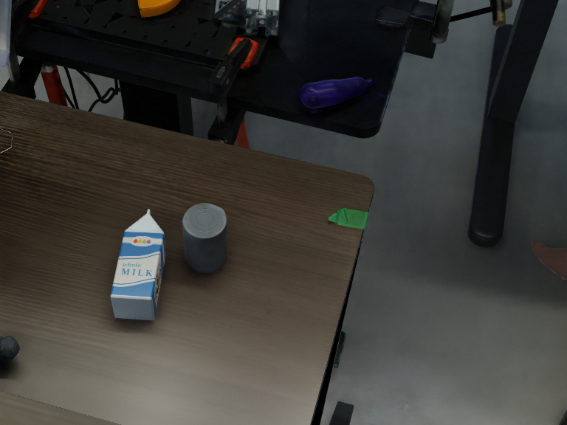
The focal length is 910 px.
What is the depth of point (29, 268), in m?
0.92
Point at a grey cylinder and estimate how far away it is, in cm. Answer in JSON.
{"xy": [212, 254], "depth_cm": 89.5}
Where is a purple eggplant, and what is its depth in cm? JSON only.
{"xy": [334, 91], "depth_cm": 101.0}
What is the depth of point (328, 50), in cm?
109.1
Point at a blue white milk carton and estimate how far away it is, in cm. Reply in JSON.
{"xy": [131, 288], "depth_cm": 85.8}
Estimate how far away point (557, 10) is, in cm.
224.6
